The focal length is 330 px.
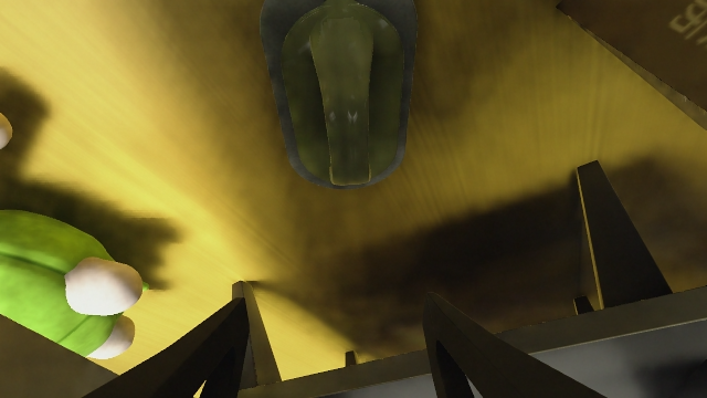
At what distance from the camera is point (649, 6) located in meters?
0.135

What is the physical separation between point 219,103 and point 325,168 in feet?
0.257

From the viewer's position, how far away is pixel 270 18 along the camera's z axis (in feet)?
0.509

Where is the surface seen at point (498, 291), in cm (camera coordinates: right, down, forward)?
(18.5, 11.7, 41.9)

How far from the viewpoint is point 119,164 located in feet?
0.783

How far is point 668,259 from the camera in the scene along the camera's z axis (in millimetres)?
386

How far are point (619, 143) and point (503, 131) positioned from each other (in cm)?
9.7

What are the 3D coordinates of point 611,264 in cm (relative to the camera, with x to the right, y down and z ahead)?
(16.9, 4.3, 21.6)

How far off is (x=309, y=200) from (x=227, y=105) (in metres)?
0.101

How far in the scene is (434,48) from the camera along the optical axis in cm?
19.2

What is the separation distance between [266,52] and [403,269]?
0.271 metres

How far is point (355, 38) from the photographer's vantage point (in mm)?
153

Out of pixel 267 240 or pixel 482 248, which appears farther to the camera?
pixel 482 248

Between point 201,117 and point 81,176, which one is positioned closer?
point 201,117

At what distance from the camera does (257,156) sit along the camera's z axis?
241mm

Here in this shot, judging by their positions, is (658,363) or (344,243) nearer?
(658,363)

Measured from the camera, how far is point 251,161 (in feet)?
0.802

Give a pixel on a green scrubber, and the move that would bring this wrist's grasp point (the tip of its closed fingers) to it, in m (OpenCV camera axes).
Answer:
[357,55], offset (0.007, -0.103, 0.044)
